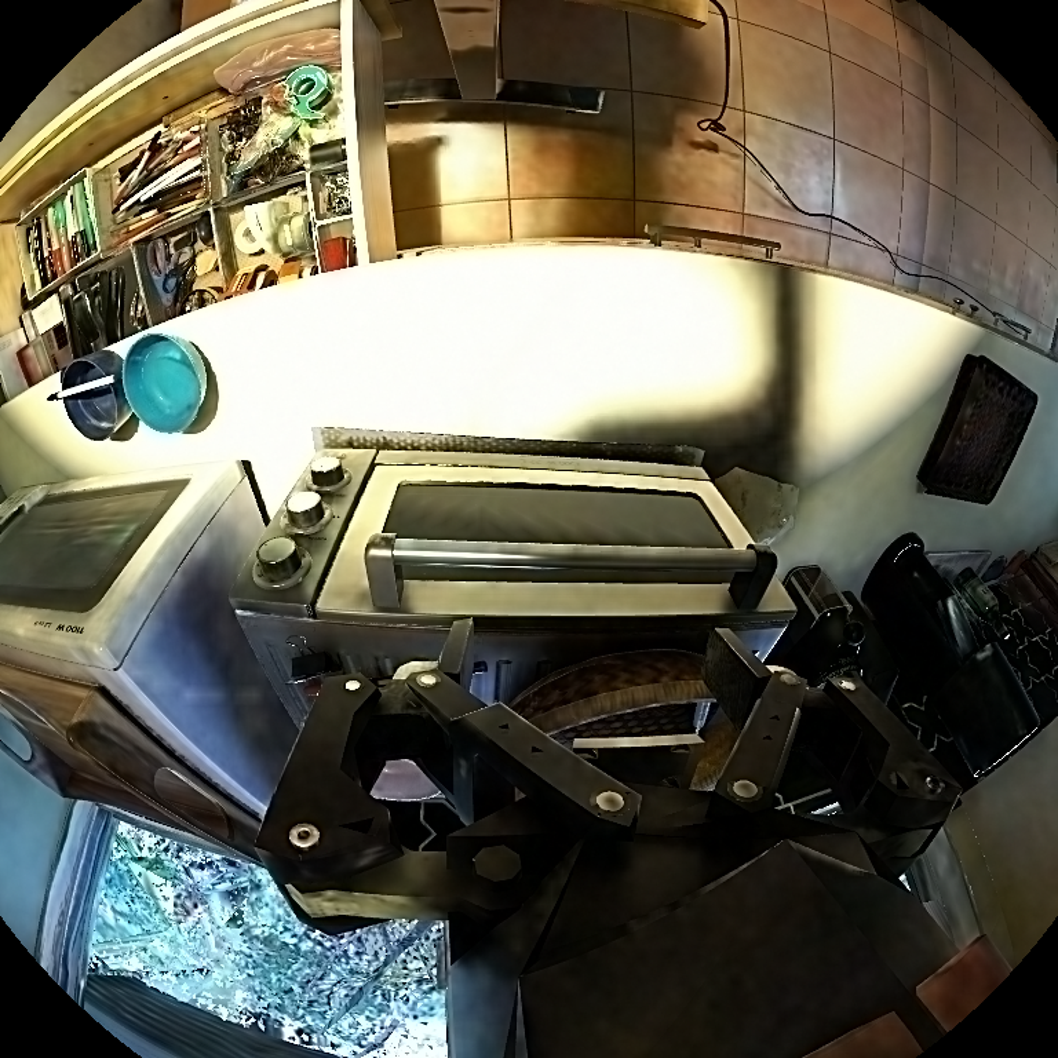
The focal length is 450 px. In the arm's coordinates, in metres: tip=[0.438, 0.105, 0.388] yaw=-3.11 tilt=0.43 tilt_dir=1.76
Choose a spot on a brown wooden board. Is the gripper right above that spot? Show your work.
Brown wooden board: at (124, 754)
Going straight down, the gripper lands at: (528, 367)
Error right in the picture ≈ -0.346 m
Error up in the picture ≈ -0.180 m
Picture right, in the arm's axes = (cos(yaw), sin(yaw)) = (cos(-3.11), sin(-3.11)) = (-1.000, -0.032)
Picture up, in the arm's axes = (-sin(yaw), cos(yaw)) = (0.032, -1.000)
Move = error right · picture right + error up · picture up = -0.346 · (-1.000, -0.032) + (-0.180) · (0.032, -1.000) = (0.340, 0.191) m
New position = tip + move = (0.438, 0.105) + (0.340, 0.191) = (0.778, 0.296) m
Distance to move = √(0.340² + 0.191²) = 0.390 m
Lined up (within 0.02 m)? 0.390 ≥ 0.02, so no
